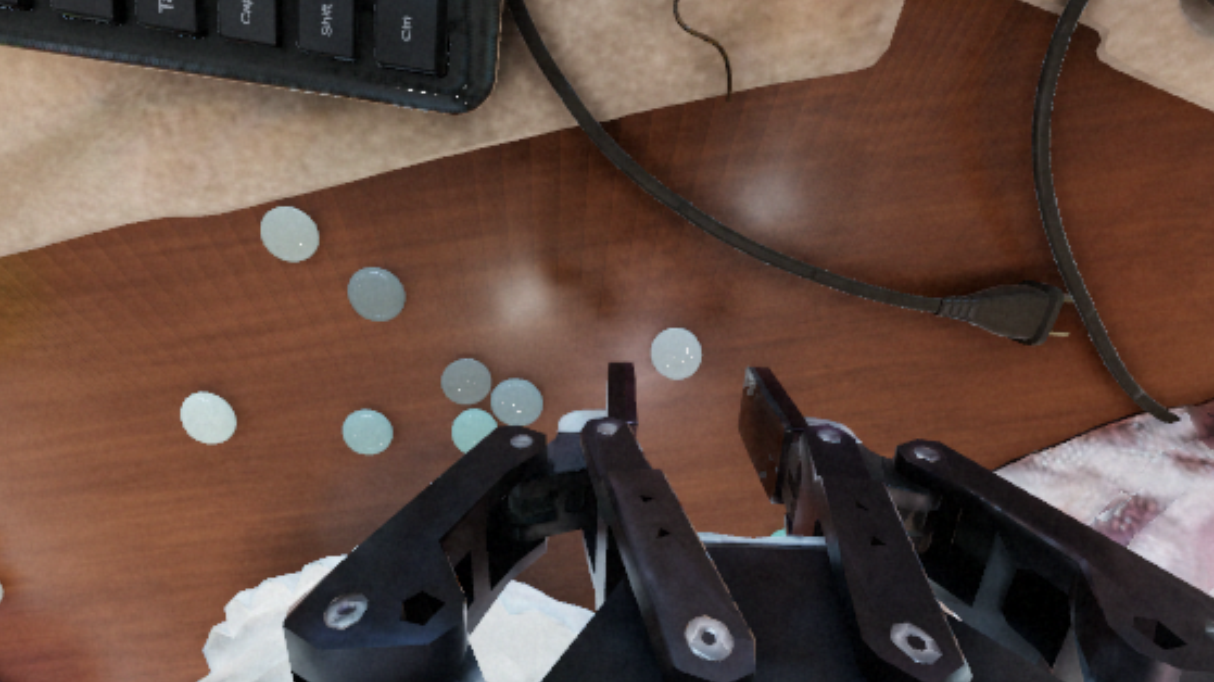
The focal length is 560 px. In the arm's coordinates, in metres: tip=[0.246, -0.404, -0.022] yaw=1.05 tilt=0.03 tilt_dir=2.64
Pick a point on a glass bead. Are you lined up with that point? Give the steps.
Glass bead: pixel (676, 344)
Where the gripper would land: (669, 349)
Error right in the image ≈ 0.003 m
Error up in the image ≈ 0.001 m
Image right, in the arm's axes = (cos(yaw), sin(yaw)) = (cos(1.05), sin(1.05)) = (0.498, 0.867)
Image up, in the arm's axes = (-sin(yaw), cos(yaw)) = (-0.867, 0.498)
Move = error right × image right + error up × image up = 0.003 × (0.498, 0.867) + 0.001 × (-0.867, 0.498) = (0.001, 0.003) m
Target = tip + move = (0.246, -0.404) + (0.001, 0.003) = (0.247, -0.401) m
Length of the move = √(0.001² + 0.003²) = 0.003 m
Lined up (within 0.02 m)? 0.003 < 0.02, so yes
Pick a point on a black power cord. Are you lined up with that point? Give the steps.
Black power cord: pixel (1030, 316)
Where the gripper would land: (669, 349)
Error right in the image ≈ 0.121 m
Error up in the image ≈ 0.021 m
Image right, in the arm's axes = (cos(yaw), sin(yaw)) = (cos(1.05), sin(1.05)) = (0.498, 0.867)
Image up, in the arm's axes = (-sin(yaw), cos(yaw)) = (-0.867, 0.498)
Move = error right × image right + error up × image up = 0.121 × (0.498, 0.867) + 0.021 × (-0.867, 0.498) = (0.042, 0.115) m
Target = tip + move = (0.246, -0.404) + (0.042, 0.115) = (0.288, -0.289) m
Length of the move = √(0.042² + 0.115²) = 0.122 m
Lined up (within 0.02 m)? 0.122 ≥ 0.02, so no
